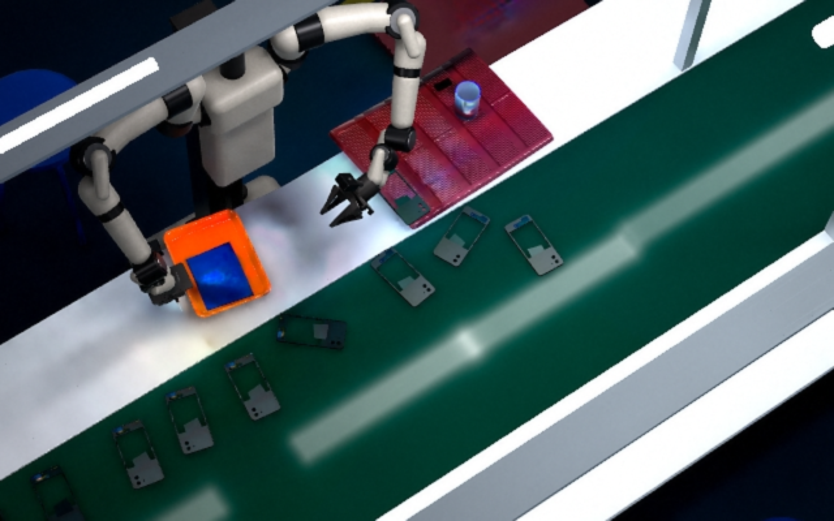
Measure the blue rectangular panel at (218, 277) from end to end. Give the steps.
Physical size ≈ 11.9 cm
Edges: (197, 287), (242, 267)
Size in the image = √((242 - 197)² + (287 - 267)²) = 49 px
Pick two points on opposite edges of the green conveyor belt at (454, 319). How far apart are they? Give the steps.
Physical size ≈ 55.6 cm
Edges: (406, 238), (519, 427)
Size in the image = √((519 - 406)² + (427 - 238)²) = 220 px
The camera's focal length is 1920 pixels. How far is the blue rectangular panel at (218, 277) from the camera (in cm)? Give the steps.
Distance from the camera = focal length × physical size / size in the image = 1920 × 11.9 / 49 = 466.3 cm
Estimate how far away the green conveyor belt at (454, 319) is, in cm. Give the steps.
Distance from the camera = focal length × physical size / size in the image = 1920 × 55.6 / 220 = 485.2 cm
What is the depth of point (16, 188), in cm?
557.2
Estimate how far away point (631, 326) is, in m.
4.608
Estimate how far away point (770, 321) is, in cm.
337.6
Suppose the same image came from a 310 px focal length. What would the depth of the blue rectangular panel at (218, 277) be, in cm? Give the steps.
Distance from the camera = focal length × physical size / size in the image = 310 × 11.9 / 49 = 75.3 cm
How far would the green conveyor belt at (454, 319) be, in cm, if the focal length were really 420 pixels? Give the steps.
Distance from the camera = focal length × physical size / size in the image = 420 × 55.6 / 220 = 106.1 cm
